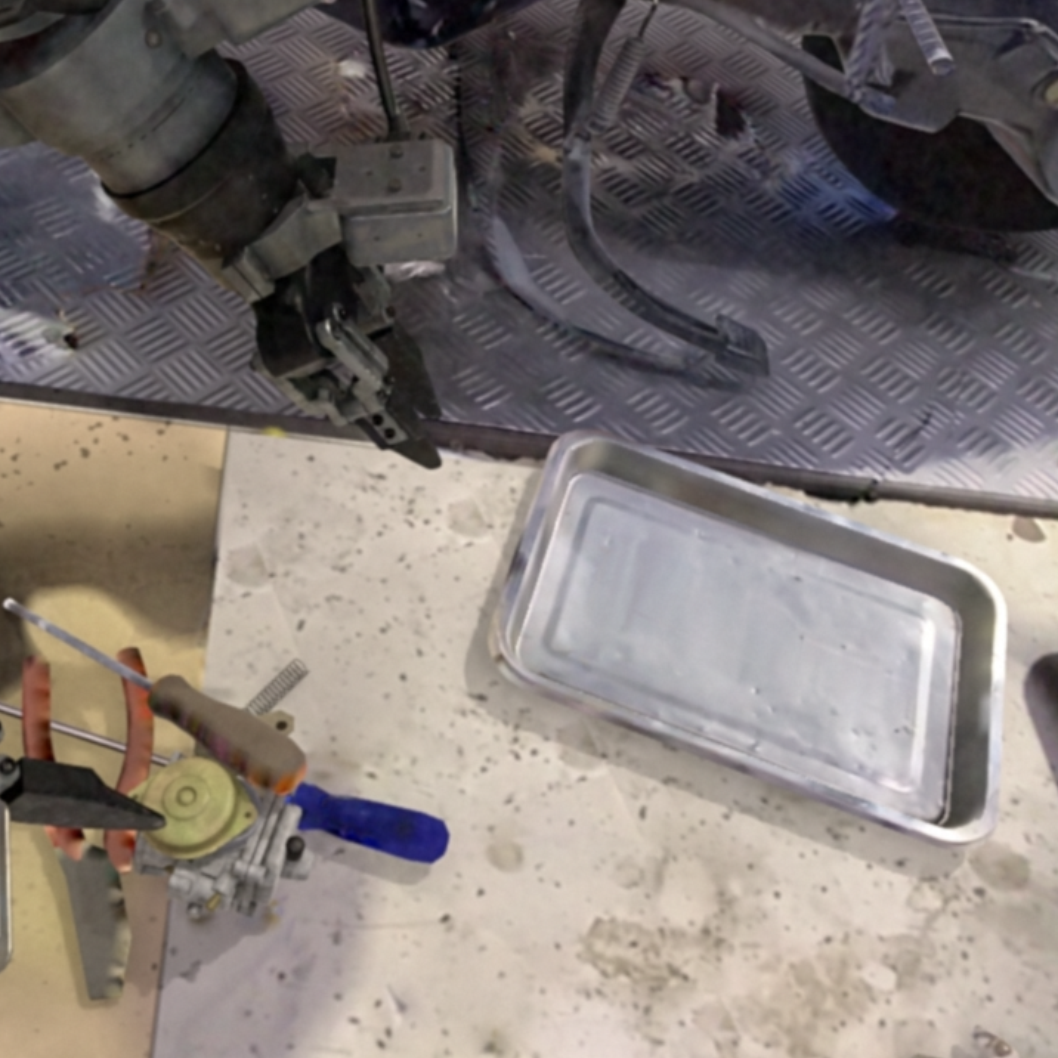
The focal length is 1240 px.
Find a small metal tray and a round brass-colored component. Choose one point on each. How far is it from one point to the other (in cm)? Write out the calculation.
Small metal tray: at (860, 621), depth ≈ 80.3 cm
Round brass-colored component: at (197, 807), depth ≈ 57.8 cm
Offset across the image ≈ 41.0 cm
Depth offset = 80.3 − 57.8 = 22.5 cm
Distance = √(offset across the image² + depth offset²) = √(41.0² + 22.5²) = 46.8 cm
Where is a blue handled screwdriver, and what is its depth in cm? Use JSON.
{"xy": [405, 841], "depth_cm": 64.9}
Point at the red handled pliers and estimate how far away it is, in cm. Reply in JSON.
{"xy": [90, 874], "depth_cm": 62.7}
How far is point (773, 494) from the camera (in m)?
0.818
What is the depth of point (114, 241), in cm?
89.7
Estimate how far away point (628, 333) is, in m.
0.922
